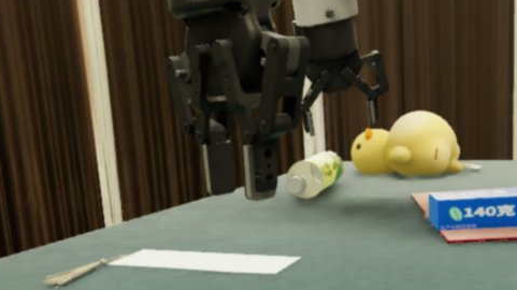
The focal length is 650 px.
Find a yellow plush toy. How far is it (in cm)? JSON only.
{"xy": [376, 154], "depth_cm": 121.5}
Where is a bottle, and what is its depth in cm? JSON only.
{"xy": [327, 163], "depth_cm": 107.7}
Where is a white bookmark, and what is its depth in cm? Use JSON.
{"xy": [162, 261], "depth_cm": 73.0}
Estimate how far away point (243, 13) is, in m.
0.404
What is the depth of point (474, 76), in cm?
180.2
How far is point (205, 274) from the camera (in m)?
0.668
